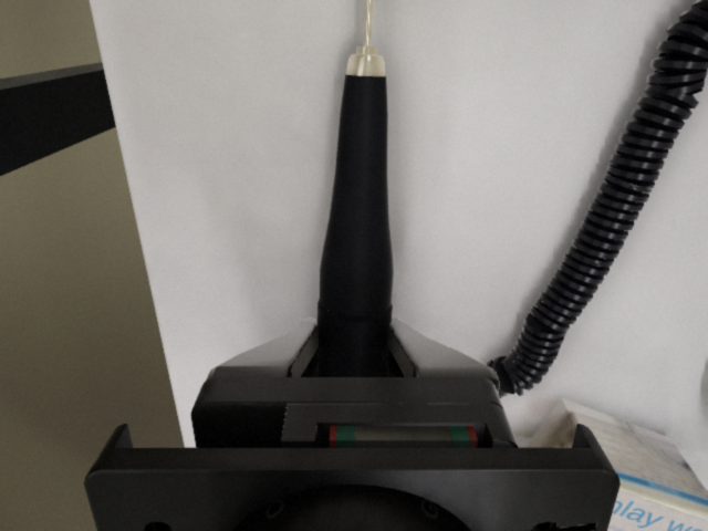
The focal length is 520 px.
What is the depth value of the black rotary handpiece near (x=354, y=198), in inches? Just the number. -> 6.4
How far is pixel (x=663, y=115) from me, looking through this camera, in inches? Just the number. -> 6.3
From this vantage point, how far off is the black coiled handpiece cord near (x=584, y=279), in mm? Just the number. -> 184
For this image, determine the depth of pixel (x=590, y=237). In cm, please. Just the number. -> 18.0
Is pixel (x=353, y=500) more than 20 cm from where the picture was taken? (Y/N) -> N
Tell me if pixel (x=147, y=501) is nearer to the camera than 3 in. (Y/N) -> N
